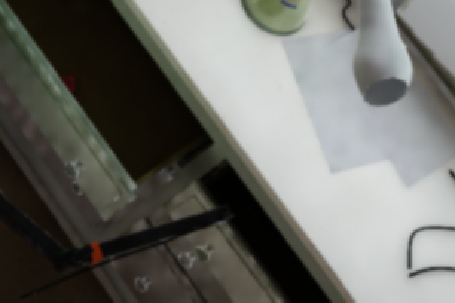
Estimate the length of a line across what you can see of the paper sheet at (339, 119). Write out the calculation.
True span ≈ 26.1 cm
Endpoints: (319, 34), (351, 169)
Span in the image = √((351 - 319)² + (169 - 34)²) = 139 px
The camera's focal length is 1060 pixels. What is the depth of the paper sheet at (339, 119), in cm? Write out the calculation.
Distance = focal length × true span / span in the image = 1060 × 26.1 / 139 = 199.0 cm
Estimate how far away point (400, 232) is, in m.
1.858
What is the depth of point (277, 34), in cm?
193.7
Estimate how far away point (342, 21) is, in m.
2.009
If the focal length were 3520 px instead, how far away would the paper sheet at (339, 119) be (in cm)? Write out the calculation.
Distance = focal length × true span / span in the image = 3520 × 26.1 / 139 = 660.9 cm
